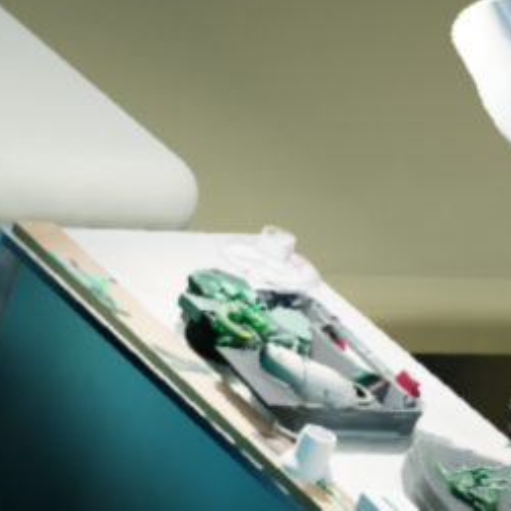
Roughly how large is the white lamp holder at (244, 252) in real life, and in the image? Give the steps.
Actual size ≈ 12.5 cm
Edge pixels: (235, 237), (320, 279)
Apparent size = √((320 - 235)² + (279 - 237)²) = 95 px
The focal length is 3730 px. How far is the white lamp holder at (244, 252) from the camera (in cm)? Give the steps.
Depth = focal length · actual size / apparent size = 3730 · 12.5 / 95 = 490.8 cm
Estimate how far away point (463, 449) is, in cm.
435.6
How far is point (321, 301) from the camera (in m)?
4.774
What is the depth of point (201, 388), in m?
4.355
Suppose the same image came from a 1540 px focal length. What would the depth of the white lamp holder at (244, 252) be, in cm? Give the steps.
Depth = focal length · actual size / apparent size = 1540 · 12.5 / 95 = 202.6 cm
